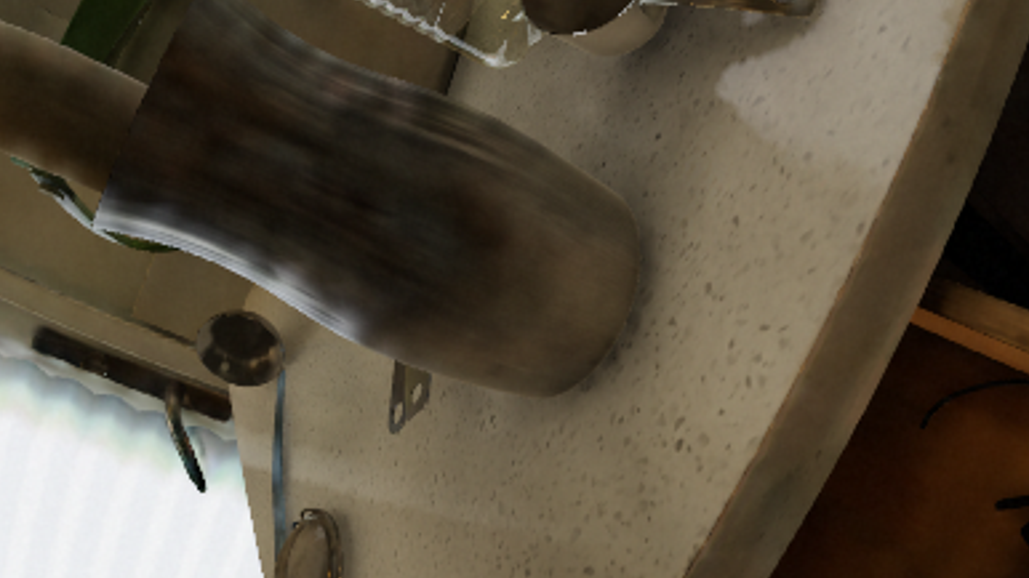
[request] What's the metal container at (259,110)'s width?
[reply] 7.6 centimetres
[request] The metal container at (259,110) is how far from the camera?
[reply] 18.4 centimetres
